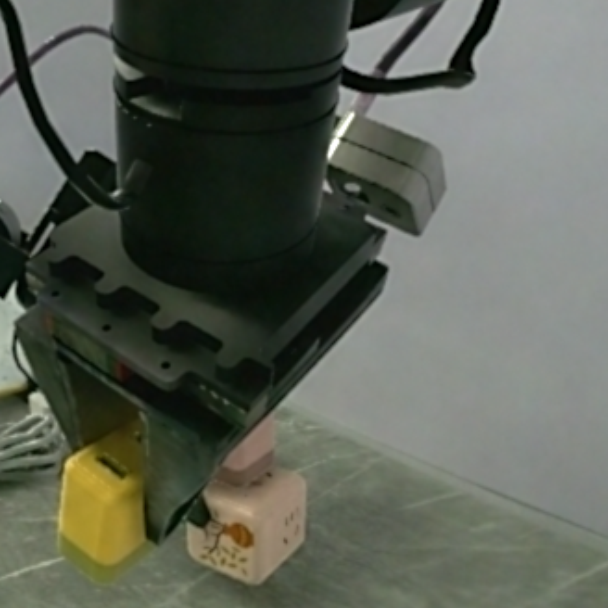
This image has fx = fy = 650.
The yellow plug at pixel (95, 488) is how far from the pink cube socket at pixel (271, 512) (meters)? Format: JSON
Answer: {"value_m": 0.20}
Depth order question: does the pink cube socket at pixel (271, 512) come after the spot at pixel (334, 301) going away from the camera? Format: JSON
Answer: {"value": true}
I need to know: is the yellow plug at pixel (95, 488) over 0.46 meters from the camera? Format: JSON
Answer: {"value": false}
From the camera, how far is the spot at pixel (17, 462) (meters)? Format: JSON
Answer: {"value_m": 0.52}
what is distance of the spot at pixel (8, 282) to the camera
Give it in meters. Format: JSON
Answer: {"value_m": 0.39}
